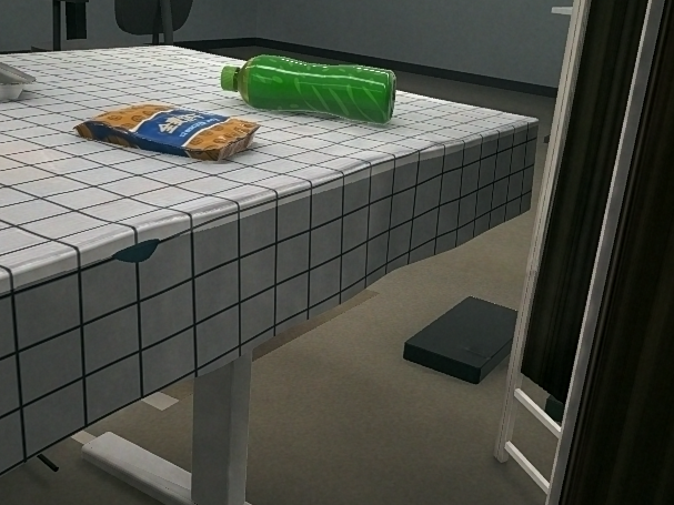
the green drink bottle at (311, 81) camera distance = 932 mm
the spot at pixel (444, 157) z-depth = 871 mm
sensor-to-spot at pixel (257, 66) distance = 945 mm
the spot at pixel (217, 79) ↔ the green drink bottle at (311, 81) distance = 263 mm
